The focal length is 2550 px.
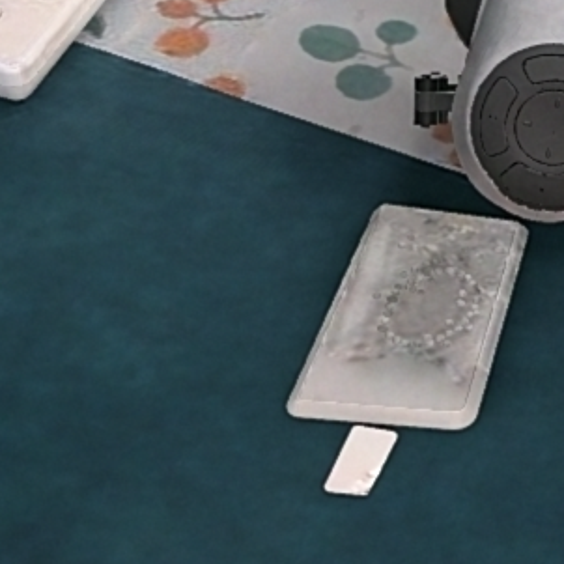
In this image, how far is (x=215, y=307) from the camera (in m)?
1.339

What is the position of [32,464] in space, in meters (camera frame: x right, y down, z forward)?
(-0.124, 0.090, 1.269)

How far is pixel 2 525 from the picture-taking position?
1242 millimetres

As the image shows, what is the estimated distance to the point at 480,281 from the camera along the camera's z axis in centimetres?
133.2

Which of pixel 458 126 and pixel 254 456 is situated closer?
pixel 458 126

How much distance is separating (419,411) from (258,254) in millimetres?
148

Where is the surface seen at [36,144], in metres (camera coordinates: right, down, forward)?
(-0.138, -0.077, 1.436)

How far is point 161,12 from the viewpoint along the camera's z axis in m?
1.512

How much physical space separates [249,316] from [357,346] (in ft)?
0.213

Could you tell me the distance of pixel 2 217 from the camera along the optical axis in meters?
1.396

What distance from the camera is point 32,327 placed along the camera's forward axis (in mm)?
1335

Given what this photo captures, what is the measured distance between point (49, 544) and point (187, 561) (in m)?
0.068

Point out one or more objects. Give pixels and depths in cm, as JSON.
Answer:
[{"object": "white rectangular slab", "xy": [413, 329], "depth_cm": 131.0}]

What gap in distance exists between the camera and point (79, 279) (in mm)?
1359

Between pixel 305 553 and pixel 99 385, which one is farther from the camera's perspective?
pixel 99 385

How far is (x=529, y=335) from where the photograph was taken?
1.313m

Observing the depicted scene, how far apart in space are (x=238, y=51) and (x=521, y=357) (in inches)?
11.44
